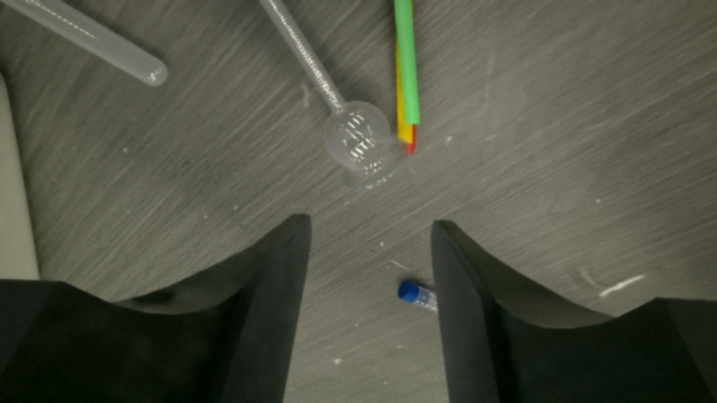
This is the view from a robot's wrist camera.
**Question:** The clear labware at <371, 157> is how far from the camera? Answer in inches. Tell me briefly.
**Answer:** Maybe 7.3 in.

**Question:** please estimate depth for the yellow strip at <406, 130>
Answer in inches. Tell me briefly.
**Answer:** Estimated at 8.1 in.

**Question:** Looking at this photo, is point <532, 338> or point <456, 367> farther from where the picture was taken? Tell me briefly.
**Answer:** Point <456, 367> is further away.

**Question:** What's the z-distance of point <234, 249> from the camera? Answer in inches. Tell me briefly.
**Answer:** Somewhere near 11.1 in.

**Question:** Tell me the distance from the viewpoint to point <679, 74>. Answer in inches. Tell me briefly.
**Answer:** 7.3 in, roughly.

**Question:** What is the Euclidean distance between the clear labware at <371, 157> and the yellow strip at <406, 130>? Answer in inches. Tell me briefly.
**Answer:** Roughly 1.2 in.

